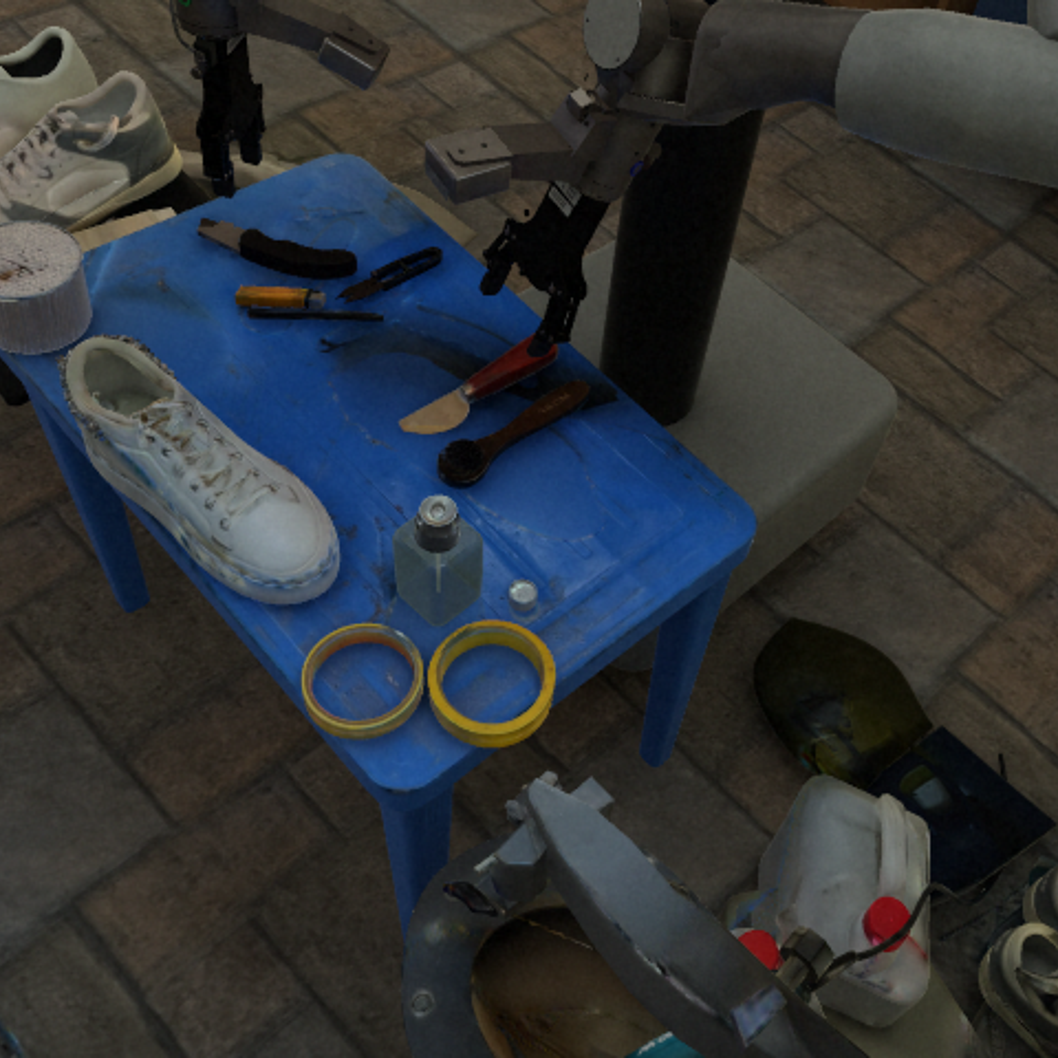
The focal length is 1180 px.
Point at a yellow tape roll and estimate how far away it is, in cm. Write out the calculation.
Position in the image: (527, 721)
Edges: (491, 619), (491, 747)
Size in the image = 747 − 619 = 128 px
Actual size ≈ 10.5 cm
Distance = focal length × actual size ÷ size in the image = 1180 × 10.5 ÷ 128 = 96.8 cm
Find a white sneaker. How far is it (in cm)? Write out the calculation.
Position in the image: (272, 547)
Edges: (66, 355), (325, 590)
Size in the image = √((325 − 66)² + (590 − 355)²) = 350 px
Actual size ≈ 27.2 cm
Distance = focal length × actual size ÷ size in the image = 1180 × 27.2 ÷ 350 = 91.7 cm
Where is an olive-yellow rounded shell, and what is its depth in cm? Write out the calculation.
Position in the image: (854, 732)
Edges: (773, 634), (892, 762)
Size in the image = √((892 − 773)² + (762 − 634)²) = 175 px
Actual size ≈ 23.2 cm
Distance = focal length × actual size ÷ size in the image = 1180 × 23.2 ÷ 175 = 156.4 cm
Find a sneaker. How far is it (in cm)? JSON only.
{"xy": [122, 131], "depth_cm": 138.5}
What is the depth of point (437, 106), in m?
2.247
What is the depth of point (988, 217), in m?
2.329
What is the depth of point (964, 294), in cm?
218.0
